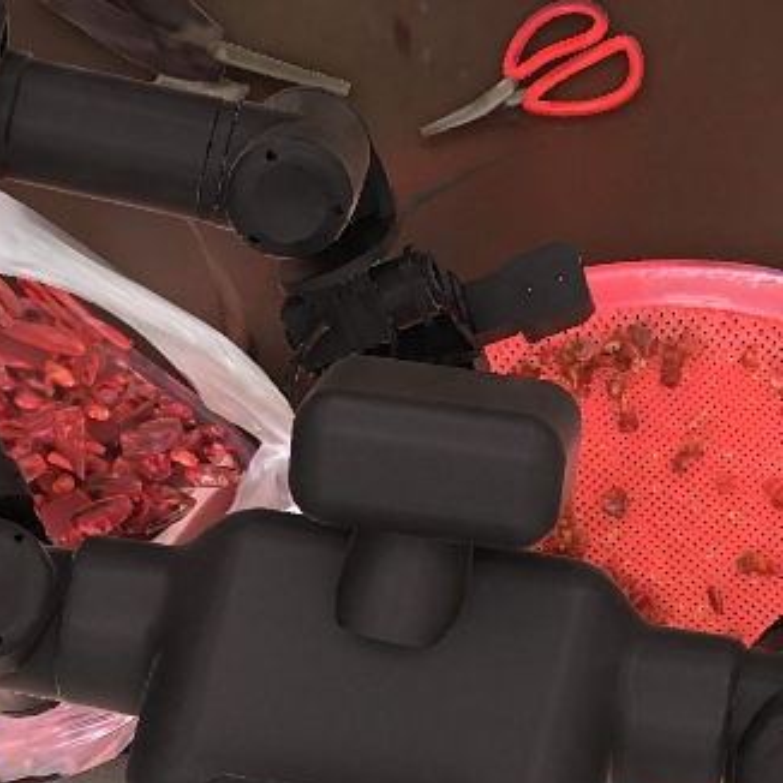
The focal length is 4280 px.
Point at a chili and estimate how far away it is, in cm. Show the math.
Position in the image: (135, 440)
Edges: (122, 444), (182, 429)
Span in pixels = √((182 − 122)² + (444 − 429)²) = 62 px
Real span ≈ 4.1 cm
Depth = focal length × real span / span in pixels = 4280 × 4.1 / 62 = 283.0 cm
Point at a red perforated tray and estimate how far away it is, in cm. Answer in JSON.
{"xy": [757, 299], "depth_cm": 297.0}
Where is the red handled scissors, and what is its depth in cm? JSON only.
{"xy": [498, 97], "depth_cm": 311.8}
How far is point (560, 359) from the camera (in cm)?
300.0
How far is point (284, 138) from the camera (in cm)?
249.1
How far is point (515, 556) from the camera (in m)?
2.368
